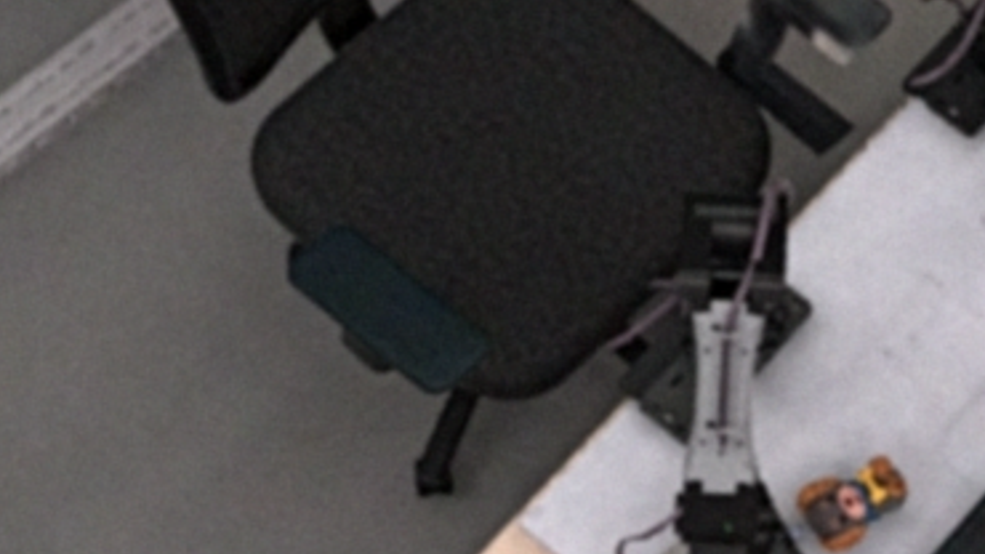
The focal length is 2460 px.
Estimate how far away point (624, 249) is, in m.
2.75
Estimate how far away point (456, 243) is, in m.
2.74
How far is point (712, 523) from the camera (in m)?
2.13
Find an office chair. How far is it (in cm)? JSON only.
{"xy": [483, 110], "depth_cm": 281.3}
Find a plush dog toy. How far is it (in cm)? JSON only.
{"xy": [863, 496], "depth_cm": 238.7}
